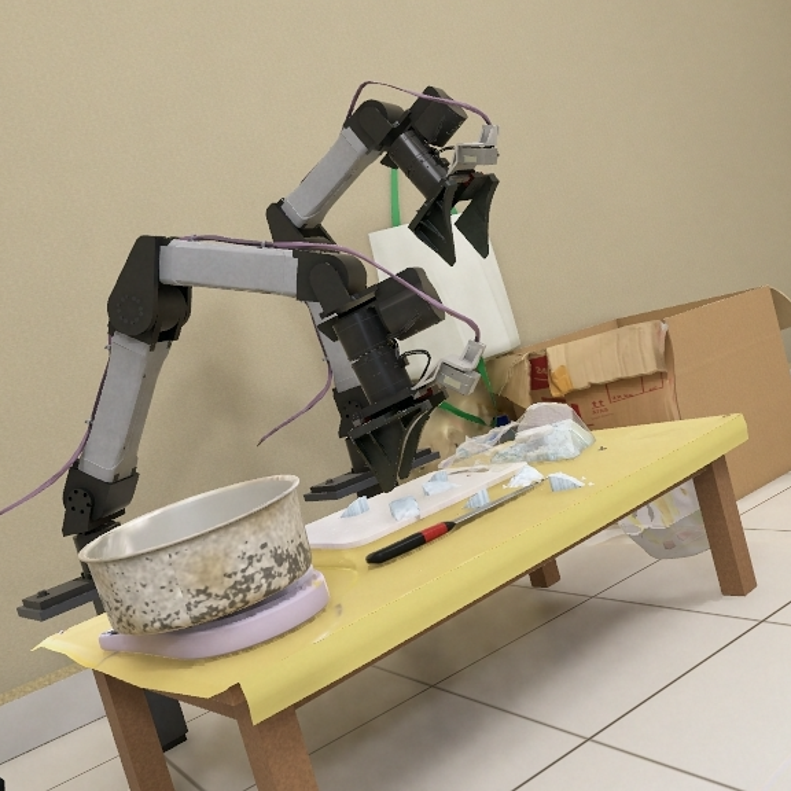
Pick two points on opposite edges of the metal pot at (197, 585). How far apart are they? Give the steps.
Actual span ≈ 17.8 cm
Edge pixels: (99, 595), (303, 521)
Span in pixels = √((303 - 99)² + (595 - 521)²) = 217 px
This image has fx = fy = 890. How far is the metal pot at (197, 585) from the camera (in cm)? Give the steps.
Depth = focal length · actual span / span in pixels = 890 · 17.8 / 217 = 73.0 cm
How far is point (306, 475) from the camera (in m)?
1.654
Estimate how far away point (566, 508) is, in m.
0.929
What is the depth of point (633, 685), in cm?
101.9
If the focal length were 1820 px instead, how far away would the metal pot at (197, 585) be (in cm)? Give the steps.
Depth = focal length · actual span / span in pixels = 1820 · 17.8 / 217 = 149.3 cm
